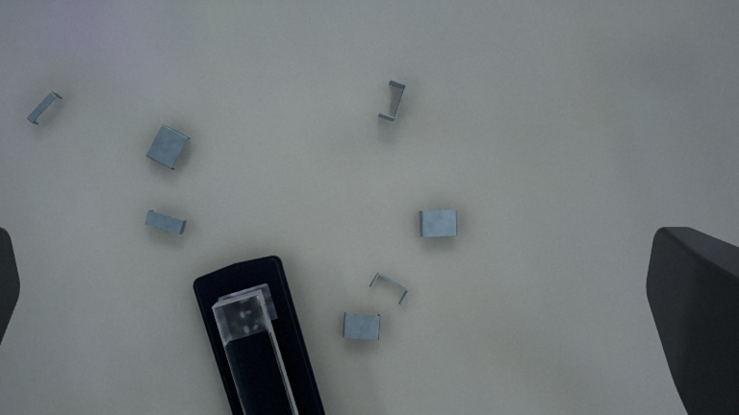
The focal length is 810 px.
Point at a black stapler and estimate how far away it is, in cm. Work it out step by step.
Pixel: (263, 335)
Edges: (214, 357), (302, 332)
Span in the image = √((302 - 214)² + (357 - 332)²) = 91 px
Real span ≈ 3.2 cm
Distance = focal length × real span / span in the image = 810 × 3.2 / 91 = 28.5 cm
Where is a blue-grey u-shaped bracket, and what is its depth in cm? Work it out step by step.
Pixel: (433, 220)
Edges: (419, 224), (456, 222)
Span in the image = √((456 - 419)² + (224 - 222)²) = 37 px
Real span ≈ 1.3 cm
Distance = focal length × real span / span in the image = 810 × 1.3 / 37 = 28.5 cm
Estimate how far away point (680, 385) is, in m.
0.099
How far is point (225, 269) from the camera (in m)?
0.281
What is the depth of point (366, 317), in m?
0.286
